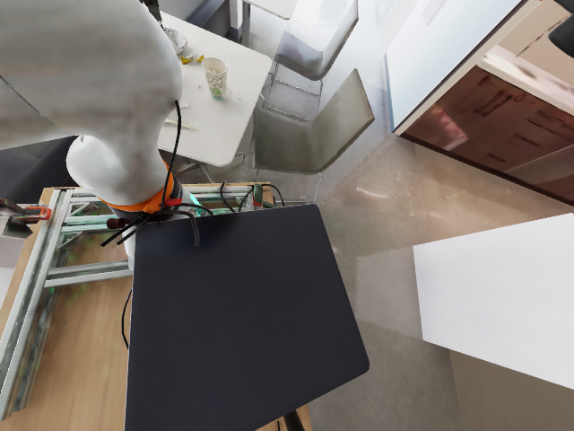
How much distance separates the camera from the grey chair at (331, 133) in cm? -> 104.6
Is it the case that the surface at (372, 252) is closer to the camera than the paper cup at (217, 79)? Answer yes or no. -> No.
What's the camera depth reading for the surface at (104, 137) in cm? -> 18.3
Assess if the surface at (296, 427) is at a larger distance from the camera than the surface at (176, 103). Answer yes or no. -> Yes.
i need the depth for the surface at (16, 116)
I need it in cm. -> 13.2
How far does the surface at (47, 185) lie from the point of view of this shot in cm? -> 71.7
Give me the range from the camera to the surface at (107, 129). I need it in cm. -> 17.5
Between the surface at (47, 185) and the surface at (296, 427), how far is it in cm? -> 124.5
